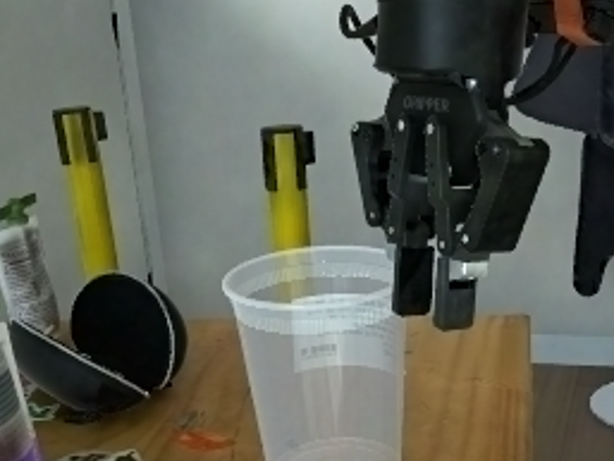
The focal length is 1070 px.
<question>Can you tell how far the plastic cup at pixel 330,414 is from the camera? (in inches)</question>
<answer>25.0</answer>
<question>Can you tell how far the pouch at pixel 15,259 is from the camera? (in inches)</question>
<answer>37.4</answer>
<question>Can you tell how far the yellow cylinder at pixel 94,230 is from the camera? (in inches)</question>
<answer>82.5</answer>
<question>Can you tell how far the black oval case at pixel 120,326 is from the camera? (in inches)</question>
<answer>36.9</answer>
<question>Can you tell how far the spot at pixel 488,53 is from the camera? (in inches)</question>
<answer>19.9</answer>
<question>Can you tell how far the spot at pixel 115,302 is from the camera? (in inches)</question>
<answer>37.1</answer>
